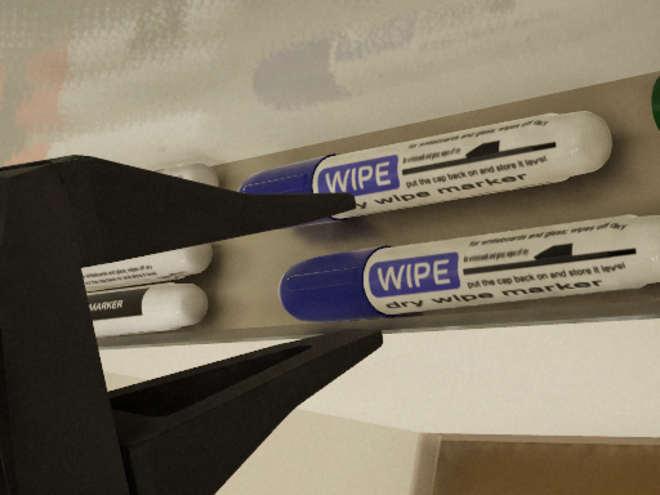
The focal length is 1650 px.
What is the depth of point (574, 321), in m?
0.373
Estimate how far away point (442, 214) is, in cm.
43.7
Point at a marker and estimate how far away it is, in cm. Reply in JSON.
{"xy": [618, 267], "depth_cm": 36.2}
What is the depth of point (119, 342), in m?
0.544
